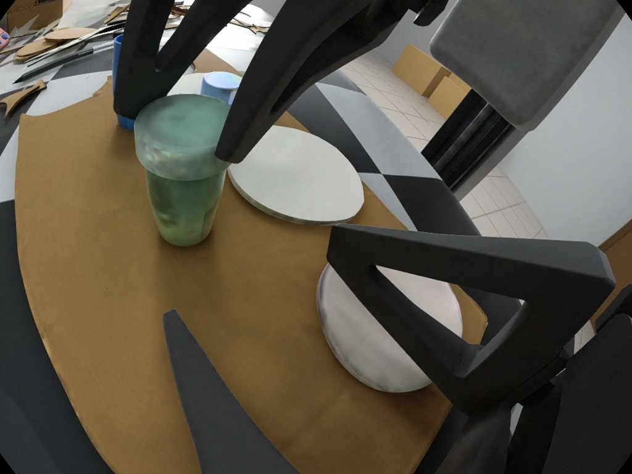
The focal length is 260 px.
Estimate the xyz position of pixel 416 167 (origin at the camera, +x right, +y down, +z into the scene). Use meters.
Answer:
(0.086, -0.060, 0.210)

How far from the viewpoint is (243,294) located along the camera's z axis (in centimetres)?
9.0

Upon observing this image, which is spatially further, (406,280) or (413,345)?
(406,280)

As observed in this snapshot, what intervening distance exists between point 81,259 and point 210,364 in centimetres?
8.1

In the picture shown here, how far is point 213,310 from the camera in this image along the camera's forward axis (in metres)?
0.083

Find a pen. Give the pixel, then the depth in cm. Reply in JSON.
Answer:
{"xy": [108, 45], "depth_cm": 14.7}

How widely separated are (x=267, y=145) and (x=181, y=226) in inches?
2.95

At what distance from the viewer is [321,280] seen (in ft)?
0.331

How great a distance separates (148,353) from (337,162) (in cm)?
13.4

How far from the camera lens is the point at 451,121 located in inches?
14.50

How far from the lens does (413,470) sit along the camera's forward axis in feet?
0.226

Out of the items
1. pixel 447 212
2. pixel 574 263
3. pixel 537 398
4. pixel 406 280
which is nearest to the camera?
pixel 574 263

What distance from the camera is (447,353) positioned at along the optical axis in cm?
7.1

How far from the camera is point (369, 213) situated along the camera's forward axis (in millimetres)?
140

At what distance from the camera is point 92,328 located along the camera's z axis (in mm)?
61

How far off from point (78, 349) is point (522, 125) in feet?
1.248

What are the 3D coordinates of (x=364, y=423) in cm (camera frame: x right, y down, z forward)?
(1.7, 6.7, 7.7)

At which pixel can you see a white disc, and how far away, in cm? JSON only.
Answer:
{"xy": [276, 176], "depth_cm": 12.4}

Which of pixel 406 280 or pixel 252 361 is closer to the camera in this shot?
pixel 252 361
